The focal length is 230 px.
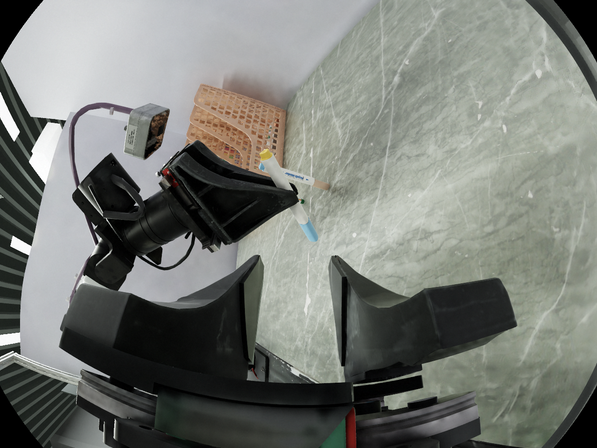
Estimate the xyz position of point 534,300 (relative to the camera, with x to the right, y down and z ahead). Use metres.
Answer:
(0.178, 0.058, 0.105)

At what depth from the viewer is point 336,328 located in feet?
0.399

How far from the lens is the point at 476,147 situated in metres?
0.170

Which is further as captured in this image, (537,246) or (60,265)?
(60,265)

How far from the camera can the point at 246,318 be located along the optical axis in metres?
0.106

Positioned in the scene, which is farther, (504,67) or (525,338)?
(504,67)

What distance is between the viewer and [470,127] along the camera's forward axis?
0.578 feet

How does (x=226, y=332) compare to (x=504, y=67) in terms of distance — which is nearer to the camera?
(x=226, y=332)

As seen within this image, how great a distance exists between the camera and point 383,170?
28.3cm

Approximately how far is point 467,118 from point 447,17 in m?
0.181

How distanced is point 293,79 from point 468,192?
582 millimetres

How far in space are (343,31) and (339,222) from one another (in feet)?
1.505

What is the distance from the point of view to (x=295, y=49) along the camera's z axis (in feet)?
1.567

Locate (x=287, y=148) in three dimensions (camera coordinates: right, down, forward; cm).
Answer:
(-3.0, -20.1, 59.7)

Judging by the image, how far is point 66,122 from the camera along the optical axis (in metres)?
0.575

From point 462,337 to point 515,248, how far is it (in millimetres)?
178

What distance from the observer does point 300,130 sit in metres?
0.544
